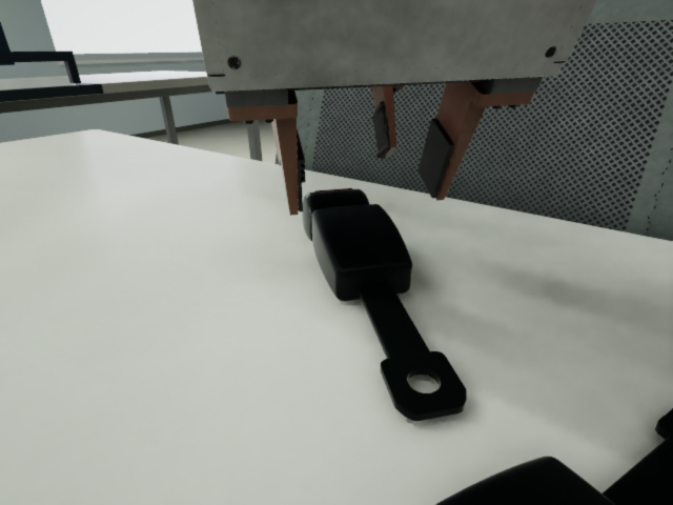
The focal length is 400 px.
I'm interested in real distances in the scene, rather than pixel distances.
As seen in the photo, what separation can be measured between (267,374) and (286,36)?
0.14 m

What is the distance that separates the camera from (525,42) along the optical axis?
0.508 ft

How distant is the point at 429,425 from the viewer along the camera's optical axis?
0.15 m

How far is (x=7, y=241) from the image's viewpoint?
12.32 inches

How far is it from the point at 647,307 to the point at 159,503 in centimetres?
24.9

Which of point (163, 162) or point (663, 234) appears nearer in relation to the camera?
point (663, 234)

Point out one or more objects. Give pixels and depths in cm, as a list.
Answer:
- black seat belt buckle (365, 264): 21.8 cm

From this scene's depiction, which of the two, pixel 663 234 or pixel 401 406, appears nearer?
pixel 401 406

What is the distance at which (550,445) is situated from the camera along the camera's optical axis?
0.14 metres

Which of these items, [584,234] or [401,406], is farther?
[584,234]

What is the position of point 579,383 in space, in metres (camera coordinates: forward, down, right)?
(0.170, 0.056, 0.104)

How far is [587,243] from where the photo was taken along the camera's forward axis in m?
0.29

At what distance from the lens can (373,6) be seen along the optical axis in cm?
13.4

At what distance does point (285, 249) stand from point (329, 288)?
6.3 centimetres

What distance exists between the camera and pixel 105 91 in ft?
4.19

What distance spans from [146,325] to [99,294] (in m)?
0.05

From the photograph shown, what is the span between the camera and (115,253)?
0.29 metres

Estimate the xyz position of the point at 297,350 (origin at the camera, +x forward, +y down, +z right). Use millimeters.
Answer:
(192, 47, -19)
